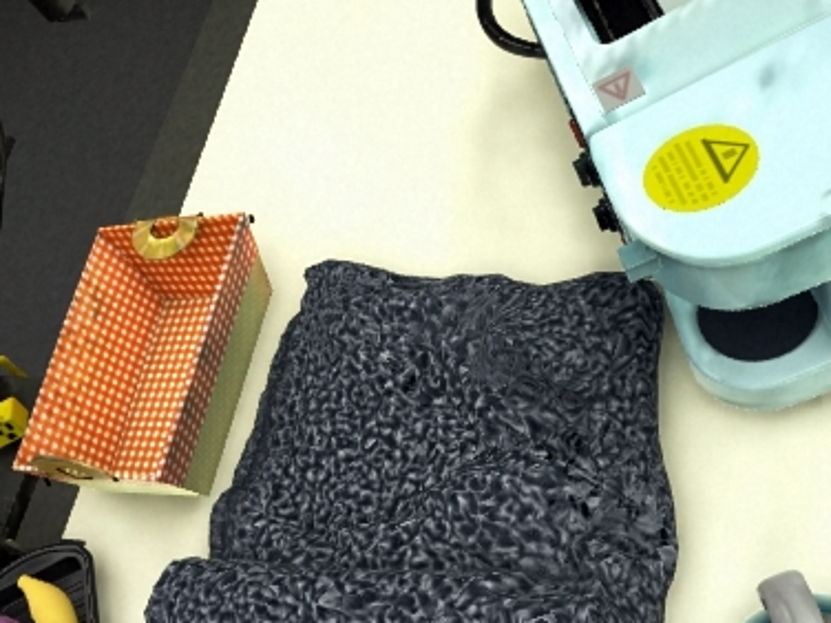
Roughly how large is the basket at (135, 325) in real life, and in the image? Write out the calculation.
Actual size ≈ 27.1 cm
Edge pixels: (107, 490), (192, 214)
Apparent size = √((192 - 107)² + (490 - 214)²) = 289 px
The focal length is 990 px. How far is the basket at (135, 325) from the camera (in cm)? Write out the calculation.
Depth = focal length × actual size / apparent size = 990 × 27.1 / 289 = 92.8 cm
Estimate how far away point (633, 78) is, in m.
0.636
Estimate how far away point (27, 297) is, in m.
2.508
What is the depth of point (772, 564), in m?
0.660
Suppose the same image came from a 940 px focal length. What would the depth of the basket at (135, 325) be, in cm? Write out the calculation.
Depth = focal length × actual size / apparent size = 940 × 27.1 / 289 = 88.1 cm
